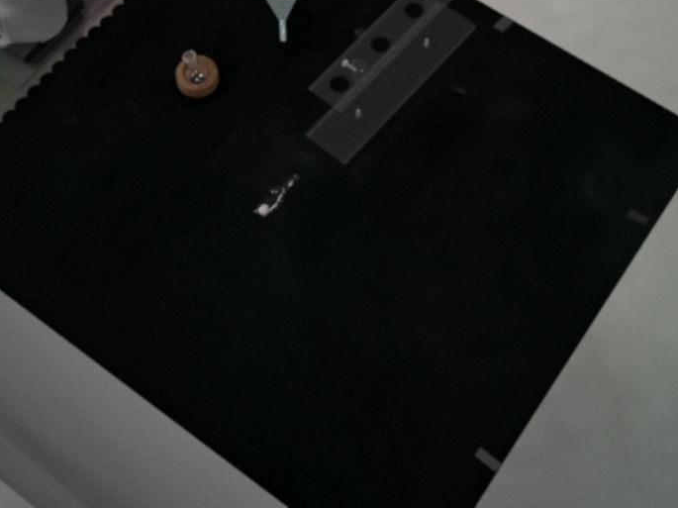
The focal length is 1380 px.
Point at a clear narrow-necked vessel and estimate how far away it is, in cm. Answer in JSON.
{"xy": [271, 194], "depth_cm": 252.7}
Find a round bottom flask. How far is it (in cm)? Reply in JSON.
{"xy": [196, 74], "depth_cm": 261.0}
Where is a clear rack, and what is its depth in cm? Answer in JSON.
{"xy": [421, 43], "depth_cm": 268.3}
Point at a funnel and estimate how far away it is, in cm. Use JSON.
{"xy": [280, 4], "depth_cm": 266.4}
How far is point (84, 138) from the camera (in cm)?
260.1
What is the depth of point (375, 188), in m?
2.535
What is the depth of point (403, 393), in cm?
233.4
